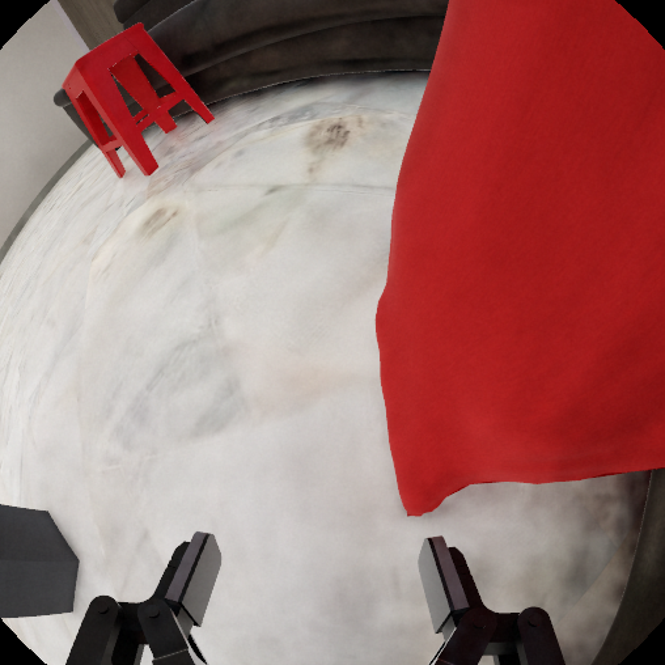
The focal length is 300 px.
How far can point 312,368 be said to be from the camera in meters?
0.310

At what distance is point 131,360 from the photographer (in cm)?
38.7

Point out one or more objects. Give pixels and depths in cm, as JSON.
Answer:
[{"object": "red stool", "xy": [100, 83], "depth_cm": 43.7}]

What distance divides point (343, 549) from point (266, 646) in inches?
6.05

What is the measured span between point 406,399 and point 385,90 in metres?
0.780

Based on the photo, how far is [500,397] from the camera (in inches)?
3.43

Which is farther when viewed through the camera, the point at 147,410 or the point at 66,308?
the point at 66,308

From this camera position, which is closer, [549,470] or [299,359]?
[549,470]

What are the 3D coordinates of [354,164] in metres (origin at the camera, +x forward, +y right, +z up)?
(0.451, 0.036, 0.282)

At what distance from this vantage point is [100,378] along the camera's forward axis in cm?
39.3

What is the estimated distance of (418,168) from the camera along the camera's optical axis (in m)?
0.117

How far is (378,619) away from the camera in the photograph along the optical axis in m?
0.182

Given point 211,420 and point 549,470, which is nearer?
point 549,470

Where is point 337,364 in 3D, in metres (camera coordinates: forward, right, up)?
(0.305, 0.005, -0.033)

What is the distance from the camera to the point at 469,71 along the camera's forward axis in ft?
0.213

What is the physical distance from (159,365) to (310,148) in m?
0.471

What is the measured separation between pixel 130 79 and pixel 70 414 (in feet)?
3.622

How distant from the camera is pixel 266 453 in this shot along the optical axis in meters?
0.281
